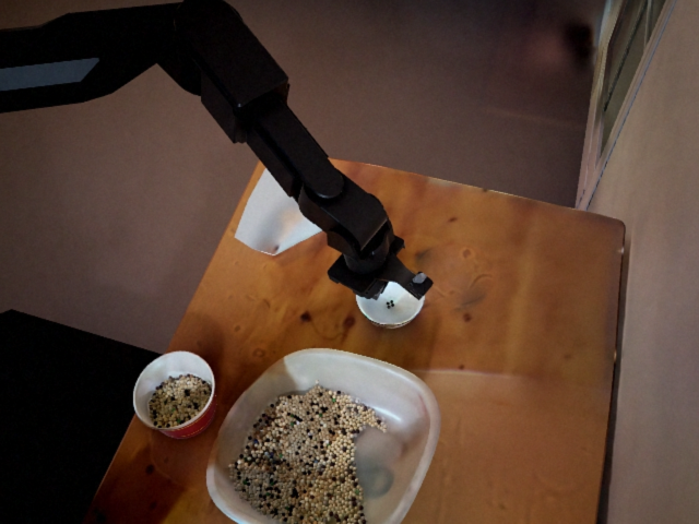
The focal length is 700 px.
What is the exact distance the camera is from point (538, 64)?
8.388 ft

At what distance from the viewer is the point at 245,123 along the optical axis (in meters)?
0.905

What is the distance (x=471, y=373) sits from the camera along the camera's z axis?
1.085m

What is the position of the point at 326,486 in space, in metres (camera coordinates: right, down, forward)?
(-0.032, 0.305, 0.947)

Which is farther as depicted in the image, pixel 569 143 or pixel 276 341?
pixel 569 143

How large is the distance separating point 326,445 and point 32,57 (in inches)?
25.02

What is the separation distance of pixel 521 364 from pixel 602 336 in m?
0.144

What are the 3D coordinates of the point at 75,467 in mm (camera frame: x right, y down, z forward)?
(-582, 438, 1483)

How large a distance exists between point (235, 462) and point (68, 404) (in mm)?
754

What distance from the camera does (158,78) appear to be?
254.8 centimetres

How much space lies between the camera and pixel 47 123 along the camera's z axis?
7.952 feet

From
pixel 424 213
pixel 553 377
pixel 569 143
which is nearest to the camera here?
pixel 553 377

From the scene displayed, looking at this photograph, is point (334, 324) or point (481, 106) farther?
point (481, 106)

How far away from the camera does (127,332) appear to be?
1955 millimetres

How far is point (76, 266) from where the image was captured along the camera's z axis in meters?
2.083

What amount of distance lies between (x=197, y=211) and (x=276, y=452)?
1.322 m

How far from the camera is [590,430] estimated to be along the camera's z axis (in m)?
1.031
